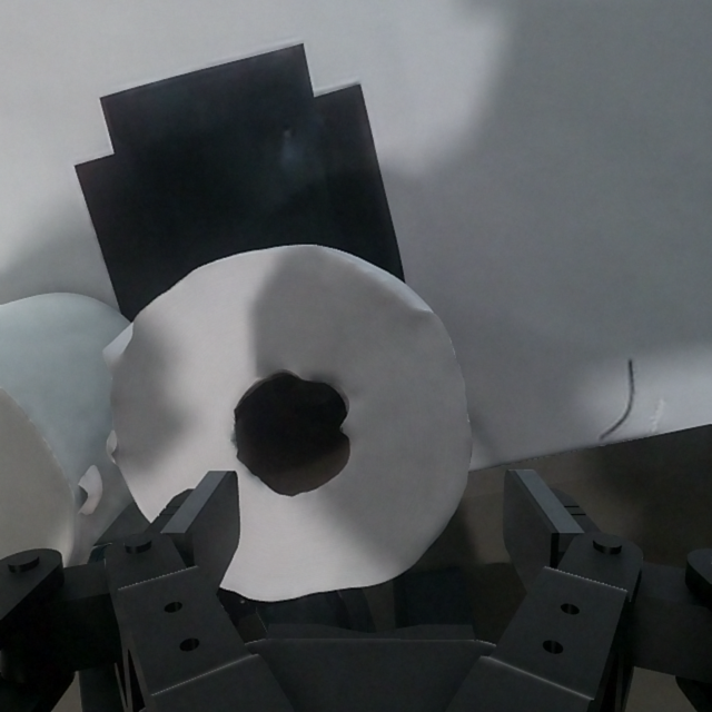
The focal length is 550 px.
Which lies at a shorter distance from the camera: the white toilet paper roll @ [179, 377] or the spot at [639, 304]? The white toilet paper roll @ [179, 377].
Which is the more distant of the spot at [261, 208] and the spot at [313, 615]? The spot at [313, 615].
Looking at this photo, what's the depth of the spot at [628, 686] (m)? About 0.095 m.
the spot at [539, 189] further from lens than the spot at [454, 486] Yes.
From the camera, how far is the spot at [5, 358] (m)? About 0.208 m.
